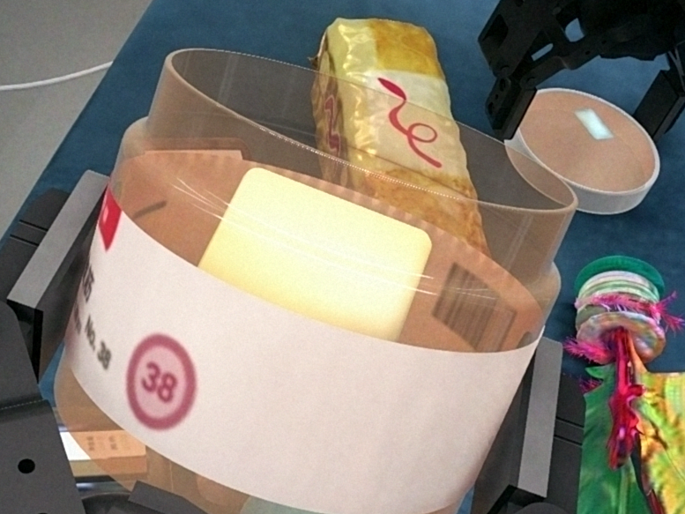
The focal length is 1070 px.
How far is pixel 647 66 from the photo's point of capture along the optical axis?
67.9 centimetres

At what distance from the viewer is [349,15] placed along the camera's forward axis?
24.88 inches

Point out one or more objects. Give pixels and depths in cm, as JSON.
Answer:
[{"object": "colourful feather shuttlecock", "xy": [624, 307], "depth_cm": 48.1}]

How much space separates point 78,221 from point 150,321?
1.29 inches

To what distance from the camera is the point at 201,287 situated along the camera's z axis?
0.164m

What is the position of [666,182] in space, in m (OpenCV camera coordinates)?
(0.181, -0.041, 0.606)

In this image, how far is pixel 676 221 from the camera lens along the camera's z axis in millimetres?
586

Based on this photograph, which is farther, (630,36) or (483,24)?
(483,24)

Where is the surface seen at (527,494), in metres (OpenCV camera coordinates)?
(0.031, 0.040, 0.180)

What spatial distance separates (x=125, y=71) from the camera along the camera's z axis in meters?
0.549

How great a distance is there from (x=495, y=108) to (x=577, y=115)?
0.061m

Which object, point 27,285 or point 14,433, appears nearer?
point 14,433

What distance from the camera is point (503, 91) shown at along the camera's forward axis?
0.556 metres

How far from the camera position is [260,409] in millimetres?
166

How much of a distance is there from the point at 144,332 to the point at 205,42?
43.1cm

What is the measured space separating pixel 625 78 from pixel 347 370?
54.5cm

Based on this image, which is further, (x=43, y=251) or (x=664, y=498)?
(x=664, y=498)

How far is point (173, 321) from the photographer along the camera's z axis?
0.551 ft
